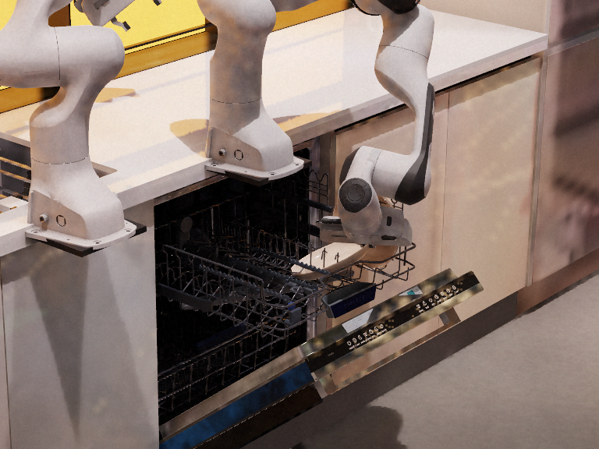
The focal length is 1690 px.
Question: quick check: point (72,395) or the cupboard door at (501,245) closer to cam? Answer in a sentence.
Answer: That's point (72,395).

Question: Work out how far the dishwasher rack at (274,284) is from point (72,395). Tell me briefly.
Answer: roughly 0.55 m

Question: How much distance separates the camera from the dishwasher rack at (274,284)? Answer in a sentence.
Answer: The depth is 3.75 m.

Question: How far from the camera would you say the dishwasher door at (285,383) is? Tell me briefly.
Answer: Roughly 3.40 m.

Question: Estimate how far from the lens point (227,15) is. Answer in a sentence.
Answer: The camera is 3.41 m from point (227,15).

